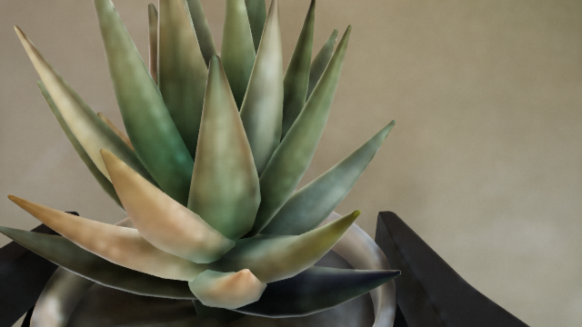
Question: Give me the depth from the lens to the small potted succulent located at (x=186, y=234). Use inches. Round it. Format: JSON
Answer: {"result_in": 3}

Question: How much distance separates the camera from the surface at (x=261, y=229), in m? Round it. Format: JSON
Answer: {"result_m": 0.09}

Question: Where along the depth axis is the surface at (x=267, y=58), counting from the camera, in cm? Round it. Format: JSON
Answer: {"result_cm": 7}

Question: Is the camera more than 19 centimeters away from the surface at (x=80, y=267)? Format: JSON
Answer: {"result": false}

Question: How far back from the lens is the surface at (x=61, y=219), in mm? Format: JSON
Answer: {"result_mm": 69}

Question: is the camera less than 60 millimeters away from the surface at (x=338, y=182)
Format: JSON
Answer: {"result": false}

